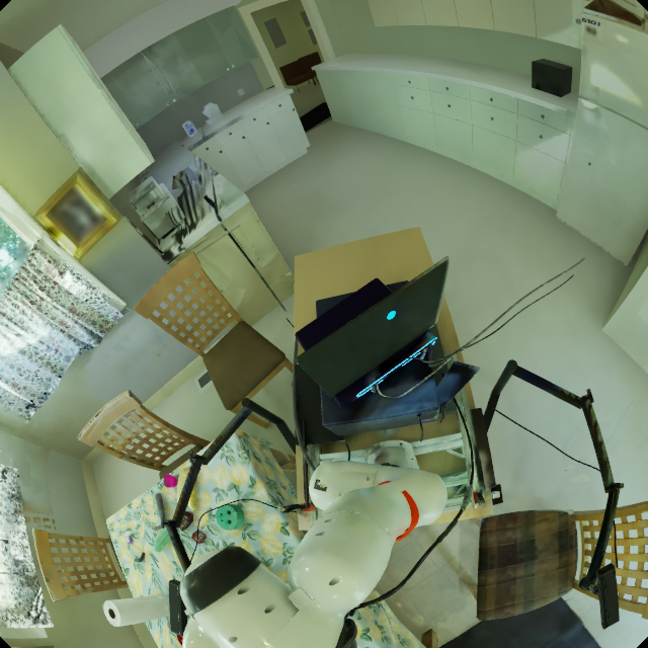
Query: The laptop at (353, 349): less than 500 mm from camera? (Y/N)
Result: N
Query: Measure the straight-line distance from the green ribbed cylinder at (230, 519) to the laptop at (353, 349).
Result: around 748 mm
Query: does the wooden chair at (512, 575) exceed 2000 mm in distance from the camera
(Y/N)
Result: N
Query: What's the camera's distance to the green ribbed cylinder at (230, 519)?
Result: around 875 mm
